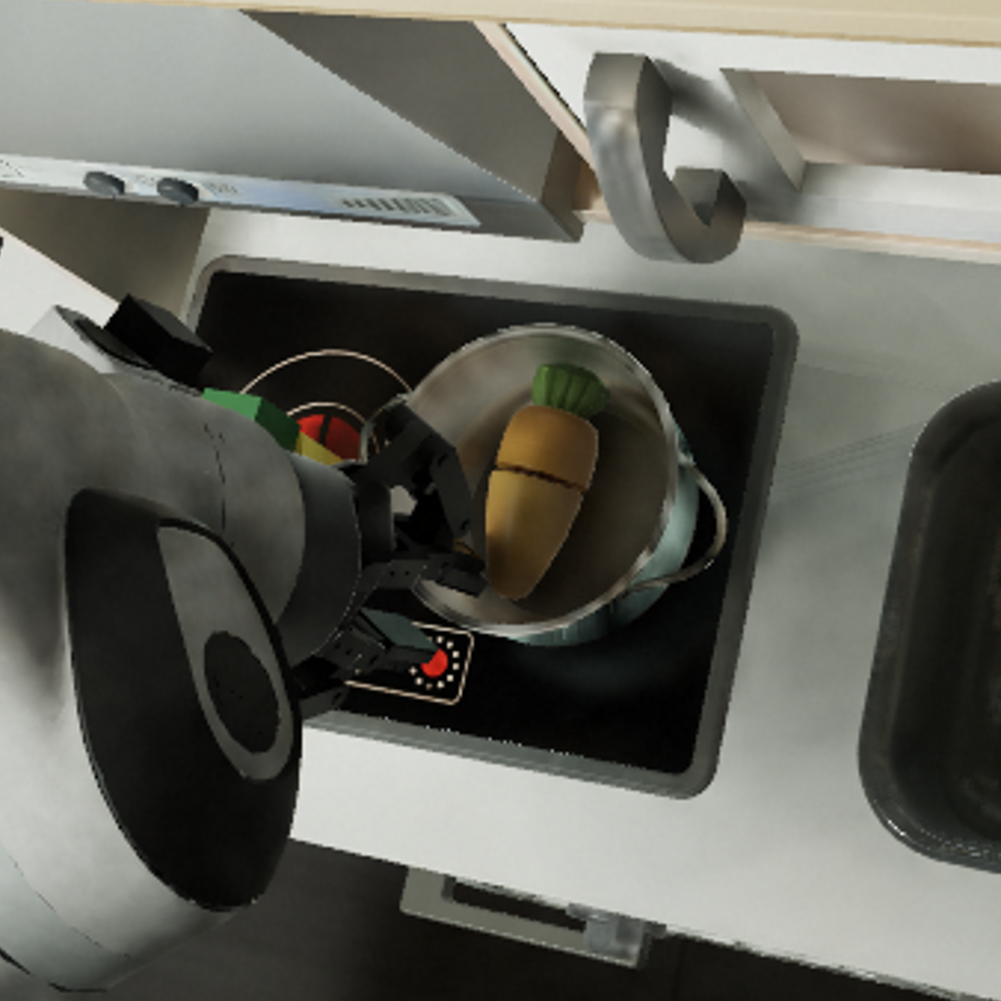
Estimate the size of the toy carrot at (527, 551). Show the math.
Actual size ~ 4.7 cm
Endpoints: (522, 597), (537, 477)
Apparent size = sqrt((537 - 522)**2 + (597 - 477)**2) = 121 px
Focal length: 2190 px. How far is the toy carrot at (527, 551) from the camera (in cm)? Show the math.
Distance from the camera = focal length * actual size / apparent size = 2190 * 4.7 / 121 = 85.1 cm
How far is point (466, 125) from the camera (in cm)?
61.1
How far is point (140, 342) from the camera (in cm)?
71.9
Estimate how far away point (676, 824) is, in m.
0.812
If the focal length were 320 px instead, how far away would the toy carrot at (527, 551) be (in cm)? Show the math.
Distance from the camera = focal length * actual size / apparent size = 320 * 4.7 / 121 = 12.4 cm
